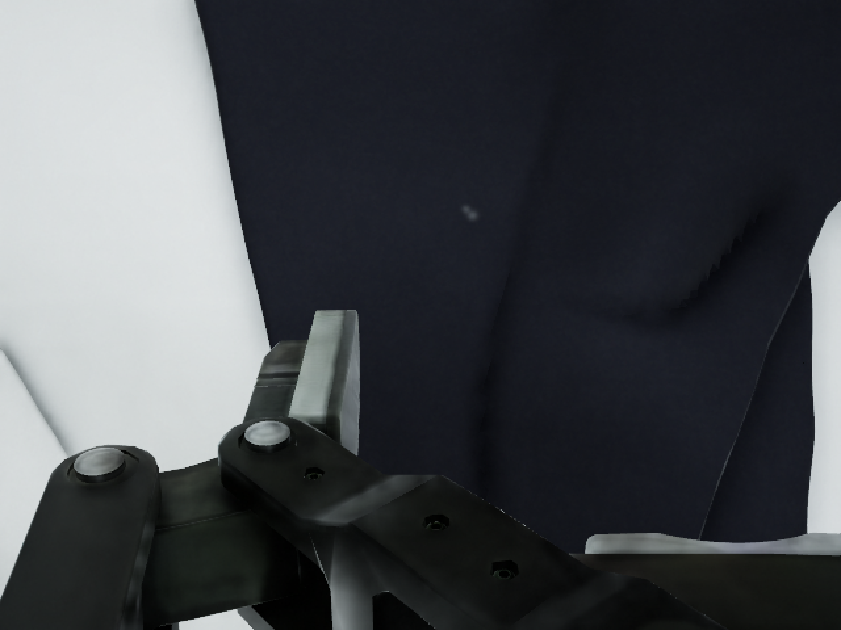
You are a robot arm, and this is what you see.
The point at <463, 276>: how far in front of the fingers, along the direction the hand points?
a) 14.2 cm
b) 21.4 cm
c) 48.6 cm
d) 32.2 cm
a)
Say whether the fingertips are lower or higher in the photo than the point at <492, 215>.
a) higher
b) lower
b)
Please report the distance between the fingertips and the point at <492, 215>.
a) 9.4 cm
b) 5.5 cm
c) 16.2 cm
c)
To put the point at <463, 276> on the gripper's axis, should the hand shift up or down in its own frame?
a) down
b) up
a)
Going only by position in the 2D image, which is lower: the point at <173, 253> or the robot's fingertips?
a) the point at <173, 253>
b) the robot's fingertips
b)
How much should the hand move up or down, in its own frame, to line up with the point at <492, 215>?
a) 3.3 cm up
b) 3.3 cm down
b)
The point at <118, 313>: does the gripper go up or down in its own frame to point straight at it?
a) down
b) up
a)
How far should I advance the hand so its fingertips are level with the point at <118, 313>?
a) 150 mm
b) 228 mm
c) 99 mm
a)
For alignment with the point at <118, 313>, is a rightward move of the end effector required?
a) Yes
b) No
b)
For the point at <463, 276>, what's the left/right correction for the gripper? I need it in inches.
0.7 in to the left
